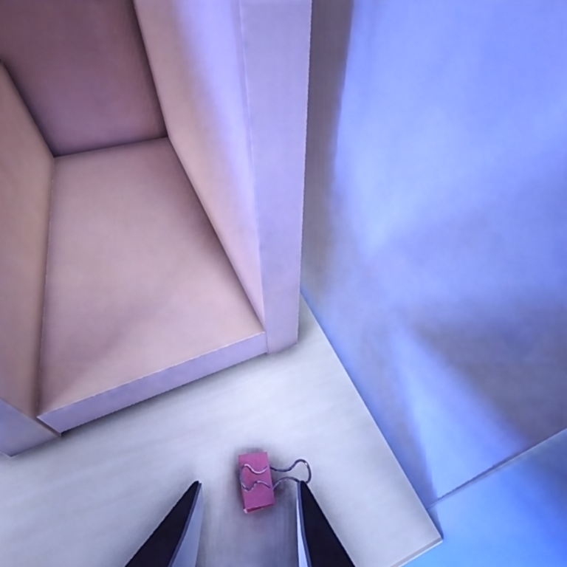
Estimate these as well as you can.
The spot at pixel (94, 505) closer than 0.045 m to the lens? Yes or no?
Answer:
No
how far away is the spot at pixel (99, 49) from the camera in this shot
Answer:
It's about 0.200 m away.
how far away is the spot at pixel (108, 167) from the camera in this shot
Answer:
0.216 m, roughly.
